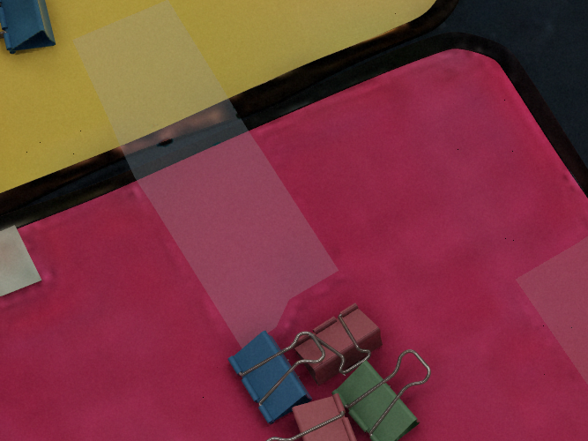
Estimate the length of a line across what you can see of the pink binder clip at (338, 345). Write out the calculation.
True size ≈ 3.3 cm
Endpoints: (306, 367), (373, 322)
Apparent size = √((373 − 306)² + (367 − 322)²) = 81 px
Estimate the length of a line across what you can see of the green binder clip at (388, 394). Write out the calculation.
True size ≈ 3.8 cm
Endpoints: (356, 422), (426, 362)
Apparent size = √((426 − 356)² + (422 − 362)²) = 92 px
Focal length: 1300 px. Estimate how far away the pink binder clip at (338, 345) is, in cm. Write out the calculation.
Distance = focal length × true size ÷ apparent size = 1300 × 3.3 ÷ 81 = 53.0 cm
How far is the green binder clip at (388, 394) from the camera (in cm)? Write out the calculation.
Distance = focal length × true size ÷ apparent size = 1300 × 3.8 ÷ 92 = 53.7 cm
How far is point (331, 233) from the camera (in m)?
0.556
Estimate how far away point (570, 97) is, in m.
0.597
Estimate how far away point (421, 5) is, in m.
0.603
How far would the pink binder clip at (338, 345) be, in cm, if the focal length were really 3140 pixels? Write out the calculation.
Distance = focal length × true size ÷ apparent size = 3140 × 3.3 ÷ 81 = 127.9 cm
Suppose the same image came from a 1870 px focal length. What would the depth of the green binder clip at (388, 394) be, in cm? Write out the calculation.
Distance = focal length × true size ÷ apparent size = 1870 × 3.8 ÷ 92 = 77.2 cm
